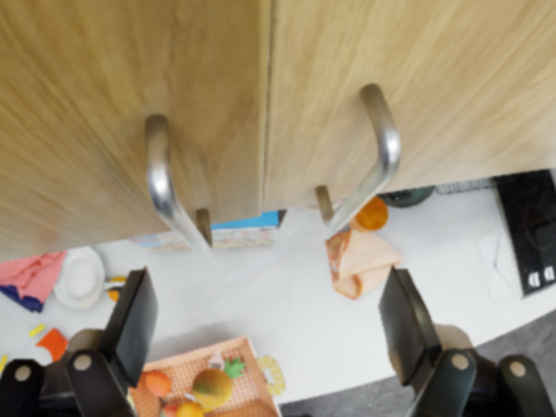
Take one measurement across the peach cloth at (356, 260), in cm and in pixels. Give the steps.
Real span ≈ 15.3 cm
Edge pixels: (332, 236), (380, 283)
Span in pixels = √((380 - 332)² + (283 - 236)²) = 67 px
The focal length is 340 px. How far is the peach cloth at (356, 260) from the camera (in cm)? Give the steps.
Depth = focal length × real span / span in pixels = 340 × 15.3 / 67 = 77.6 cm
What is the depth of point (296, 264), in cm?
73.8
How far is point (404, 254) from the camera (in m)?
0.75
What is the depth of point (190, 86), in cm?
9.1
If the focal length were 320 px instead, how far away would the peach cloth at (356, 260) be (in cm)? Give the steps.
Depth = focal length × real span / span in pixels = 320 × 15.3 / 67 = 73.1 cm
